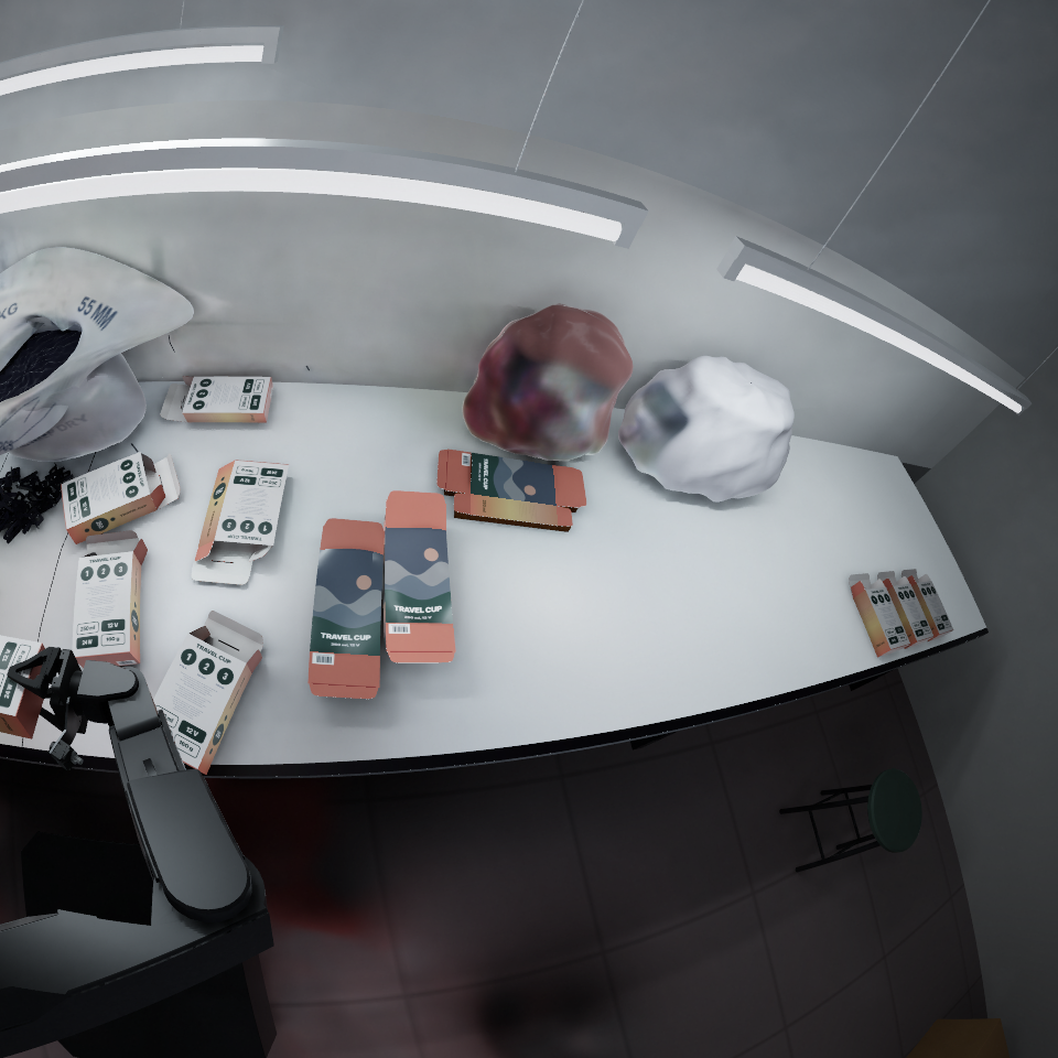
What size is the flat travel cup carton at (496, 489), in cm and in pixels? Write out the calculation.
Real size ≈ 33.2 cm
Opposite edges: (436, 481), (586, 502)
Size in the image = √((586 − 436)² + (502 − 481)²) = 151 px
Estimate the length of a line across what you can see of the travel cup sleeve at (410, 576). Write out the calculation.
Real size ≈ 11.8 cm
Opposite edges: (383, 576), (449, 576)
Size in the image = 449 − 383 = 66 px
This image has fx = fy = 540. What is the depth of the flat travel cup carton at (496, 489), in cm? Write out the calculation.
Distance from the camera = focal length × real size / size in the image = 540 × 33.2 / 151 = 118.7 cm
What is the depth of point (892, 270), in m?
1.16
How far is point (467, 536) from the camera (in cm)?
106.7
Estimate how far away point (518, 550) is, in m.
1.09
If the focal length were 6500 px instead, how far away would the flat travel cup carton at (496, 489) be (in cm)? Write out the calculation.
Distance from the camera = focal length × real size / size in the image = 6500 × 33.2 / 151 = 1429.1 cm
